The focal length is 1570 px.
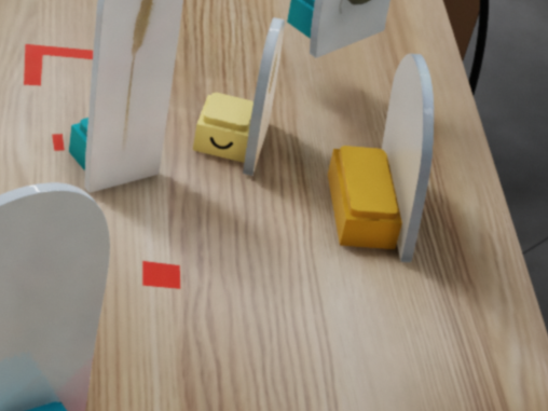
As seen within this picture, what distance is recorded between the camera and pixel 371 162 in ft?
2.929

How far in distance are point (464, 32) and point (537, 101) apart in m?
0.517

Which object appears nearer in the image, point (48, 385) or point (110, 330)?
point (48, 385)

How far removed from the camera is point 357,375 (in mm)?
792

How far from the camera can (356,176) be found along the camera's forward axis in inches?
34.65

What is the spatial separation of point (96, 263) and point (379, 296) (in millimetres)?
218

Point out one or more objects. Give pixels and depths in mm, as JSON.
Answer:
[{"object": "tall white card", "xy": [137, 64], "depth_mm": 832}]

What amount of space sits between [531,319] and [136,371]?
22.2 centimetres

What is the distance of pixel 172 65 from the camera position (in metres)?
0.846

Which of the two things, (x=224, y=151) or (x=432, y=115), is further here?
(x=224, y=151)

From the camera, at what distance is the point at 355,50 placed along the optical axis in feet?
3.370

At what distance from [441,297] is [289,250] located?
8.7 cm

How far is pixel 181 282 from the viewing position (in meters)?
0.825

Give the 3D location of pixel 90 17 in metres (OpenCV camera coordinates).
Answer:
(-0.118, -0.120, 1.005)

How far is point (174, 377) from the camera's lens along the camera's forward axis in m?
0.770

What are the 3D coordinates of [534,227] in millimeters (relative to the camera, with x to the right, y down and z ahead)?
(358, 30, 2153)

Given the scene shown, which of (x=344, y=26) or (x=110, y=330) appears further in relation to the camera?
(x=344, y=26)

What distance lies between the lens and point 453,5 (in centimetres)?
191.2
